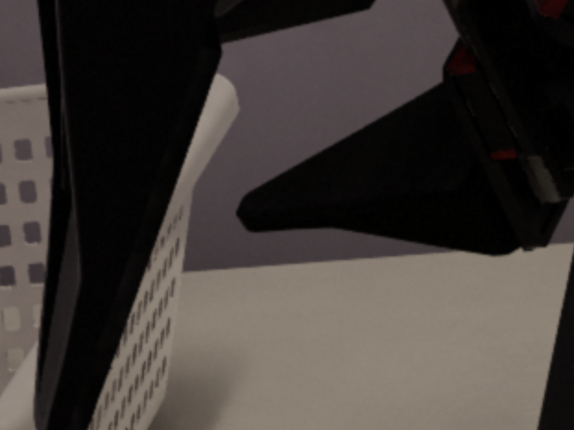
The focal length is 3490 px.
What's the depth to point 107,403? Answer: Approx. 104.9 cm.
Along the viewing direction, how far away is point 349,399? Answer: Approx. 115.5 cm.
How far off is point 471,298 from whoever took this picture? Answer: Approx. 123.6 cm.
I want to know how far point 370,329 is from the camera. Answer: Approx. 122.0 cm.
I'm checking: point 565,259 further than 90 cm from the camera? Answer: Yes.
What is the distance between the camera and point 502,148? Answer: Approx. 91.5 cm.
What's the as-the-crow-flies distance from point 471,298 to point 370,329? Answer: Approx. 4.1 cm.
